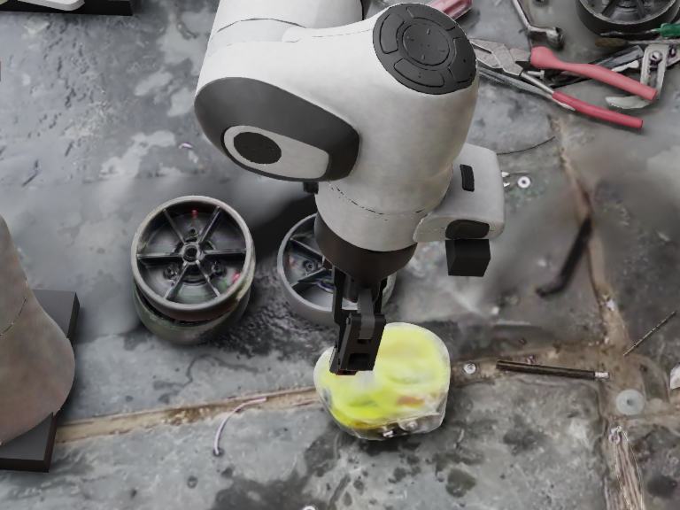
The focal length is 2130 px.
The Euclidean distance from the pink handled pliers at (490, 51) to pixel (33, 452) measures 0.6 m.
Along the camera's viewing axis, the green handled screwdriver at (674, 28) is 2.0 m out.
Measured from the camera, the pink handled pliers at (490, 51) are 2.1 m away.
The range from the camera to the silver wrench at (546, 33) is 2.1 m.
The Euclidean distance from the green handled screwdriver at (674, 28) to the black wheel at (201, 240) measures 0.5 m.
By my estimate, the black wheel at (201, 240) is 1.9 m from the camera.
The range from the camera to pixel (541, 52) is 2.0 m.
The range offset of pixel (335, 414) beyond pixel (222, 4) is 0.4 m.
